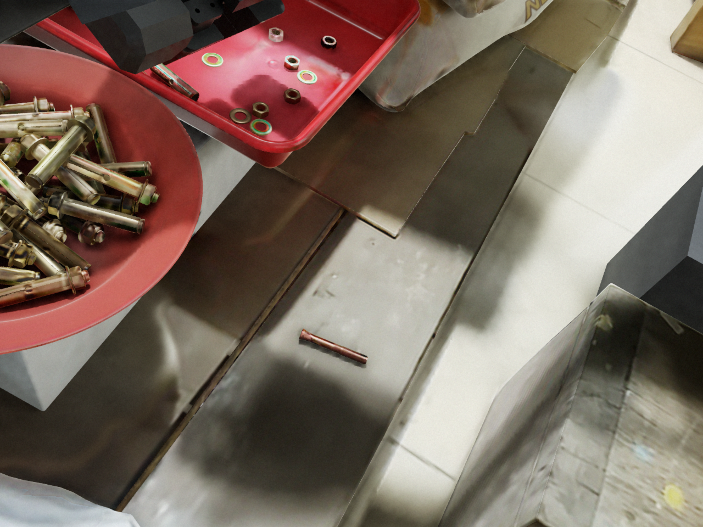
Next: the anchor bolt at (65, 256) or pixel (360, 439), which is closer to the camera?
[1] the anchor bolt at (65, 256)
[2] pixel (360, 439)
Answer: [1]
Camera distance of the stud at (306, 335)?
[1] 69.6 cm
[2] 98.0 cm
[3] 49.4 cm
Answer: [3]
Find which of the whole bolt at (50, 163) and pixel (551, 173) lies farther from the camera.
[1] pixel (551, 173)
[2] the whole bolt at (50, 163)
Answer: [1]
Depth of pixel (310, 292) from the viewer?
[1] 32.9 cm
[2] 52.7 cm
Answer: [2]
is pixel (260, 519) closer than 60 cm to the camera
[1] No
[2] Yes
Answer: [2]
Please tell me the depth of pixel (270, 357) as seen from the camera.
[1] 96.4 cm
[2] 24.4 cm
[3] 12.3 cm
[4] 48.5 cm
Answer: [4]
